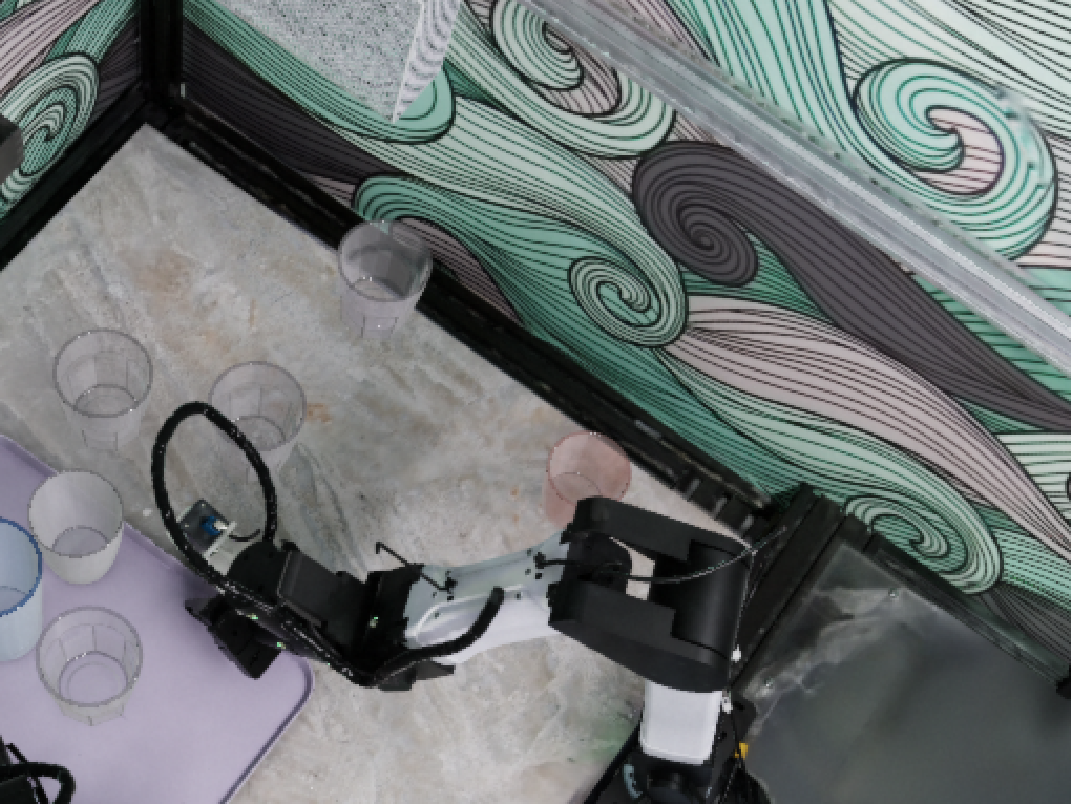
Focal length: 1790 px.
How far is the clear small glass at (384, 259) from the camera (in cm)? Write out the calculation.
Actual size ~ 10.9 cm
Opposite edges: (378, 337), (388, 218)
Apparent size = sqrt((388 - 378)**2 + (337 - 218)**2) = 119 px
Depth = focal length * actual size / apparent size = 1790 * 10.9 / 119 = 164.0 cm
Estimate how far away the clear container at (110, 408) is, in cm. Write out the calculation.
Actual size ~ 10.9 cm
Opposite edges: (102, 328), (102, 449)
Apparent size = 449 - 328 = 121 px
Depth = focal length * actual size / apparent size = 1790 * 10.9 / 121 = 161.2 cm
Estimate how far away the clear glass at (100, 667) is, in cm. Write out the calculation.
Actual size ~ 8.5 cm
Opposite edges: (38, 641), (136, 683)
Apparent size = sqrt((136 - 38)**2 + (683 - 641)**2) = 107 px
Depth = focal length * actual size / apparent size = 1790 * 8.5 / 107 = 142.2 cm
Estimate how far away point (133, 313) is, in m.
1.620
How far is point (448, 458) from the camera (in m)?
1.607
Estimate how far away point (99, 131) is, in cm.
169.7
